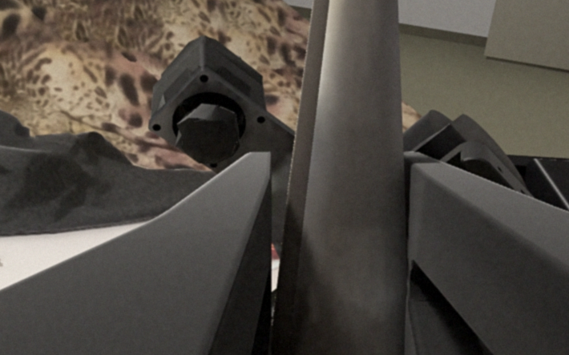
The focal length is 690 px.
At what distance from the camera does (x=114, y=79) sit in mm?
1920

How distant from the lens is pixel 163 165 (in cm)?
162.8

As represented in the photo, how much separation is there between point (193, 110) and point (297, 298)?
4.69 inches

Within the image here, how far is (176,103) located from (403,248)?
0.127 meters

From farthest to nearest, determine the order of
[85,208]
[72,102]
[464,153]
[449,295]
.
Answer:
[72,102], [85,208], [464,153], [449,295]

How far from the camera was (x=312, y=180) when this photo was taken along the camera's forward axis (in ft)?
0.241

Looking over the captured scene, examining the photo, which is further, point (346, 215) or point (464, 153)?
point (464, 153)

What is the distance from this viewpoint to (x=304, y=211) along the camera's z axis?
7.4 cm

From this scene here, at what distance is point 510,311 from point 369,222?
0.094 feet

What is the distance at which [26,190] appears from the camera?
0.597 metres

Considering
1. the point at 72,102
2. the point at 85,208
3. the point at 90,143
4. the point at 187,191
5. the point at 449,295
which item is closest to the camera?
the point at 449,295

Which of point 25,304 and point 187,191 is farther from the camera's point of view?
point 187,191

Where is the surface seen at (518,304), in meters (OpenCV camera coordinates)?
(0.015, 0.008, 0.044)

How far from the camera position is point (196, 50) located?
0.197 metres

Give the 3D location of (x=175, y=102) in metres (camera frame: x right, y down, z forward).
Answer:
(-0.030, -0.021, 0.190)

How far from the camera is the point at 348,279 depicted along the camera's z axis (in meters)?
0.075

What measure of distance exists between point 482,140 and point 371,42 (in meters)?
0.214

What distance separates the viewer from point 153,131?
19.6 cm

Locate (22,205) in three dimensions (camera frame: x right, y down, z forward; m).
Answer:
(-0.226, 0.024, 0.589)

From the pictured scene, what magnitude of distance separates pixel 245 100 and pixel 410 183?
0.408ft

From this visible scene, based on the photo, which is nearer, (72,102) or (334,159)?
(334,159)

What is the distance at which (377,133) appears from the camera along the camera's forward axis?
0.072 metres
